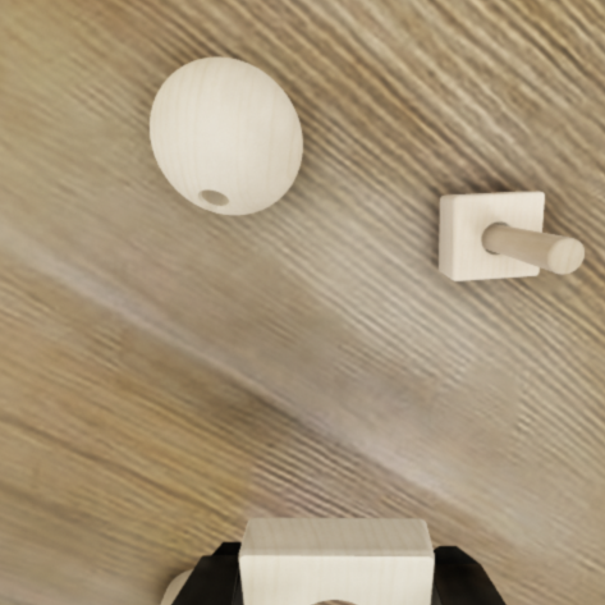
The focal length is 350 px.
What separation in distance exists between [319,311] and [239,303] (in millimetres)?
31

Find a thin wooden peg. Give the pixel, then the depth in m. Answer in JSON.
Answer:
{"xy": [551, 259], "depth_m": 0.075}

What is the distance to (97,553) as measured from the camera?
18.0 cm

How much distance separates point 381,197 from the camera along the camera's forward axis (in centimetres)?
12.1

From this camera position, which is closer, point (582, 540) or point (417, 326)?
point (417, 326)

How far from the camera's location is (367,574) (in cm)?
7.8

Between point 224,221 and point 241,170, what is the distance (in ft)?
0.14

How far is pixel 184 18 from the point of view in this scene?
0.11 m

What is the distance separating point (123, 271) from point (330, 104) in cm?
9.6

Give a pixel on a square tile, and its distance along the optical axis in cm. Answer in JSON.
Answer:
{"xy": [288, 586], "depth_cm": 8.1}

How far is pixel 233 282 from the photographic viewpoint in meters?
0.14

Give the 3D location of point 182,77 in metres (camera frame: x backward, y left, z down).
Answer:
(-0.082, 0.028, -0.053)

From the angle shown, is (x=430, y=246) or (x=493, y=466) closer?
(x=430, y=246)

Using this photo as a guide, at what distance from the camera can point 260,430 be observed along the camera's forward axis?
154mm

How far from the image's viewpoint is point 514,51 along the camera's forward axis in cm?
10.3

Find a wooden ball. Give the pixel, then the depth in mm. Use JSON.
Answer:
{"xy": [198, 122], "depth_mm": 80}

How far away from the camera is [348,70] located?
11.0 centimetres

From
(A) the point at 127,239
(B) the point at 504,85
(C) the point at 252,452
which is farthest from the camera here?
(C) the point at 252,452

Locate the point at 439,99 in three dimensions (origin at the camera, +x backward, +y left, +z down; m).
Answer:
(-0.110, -0.047, -0.069)

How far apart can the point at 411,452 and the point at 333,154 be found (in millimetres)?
128
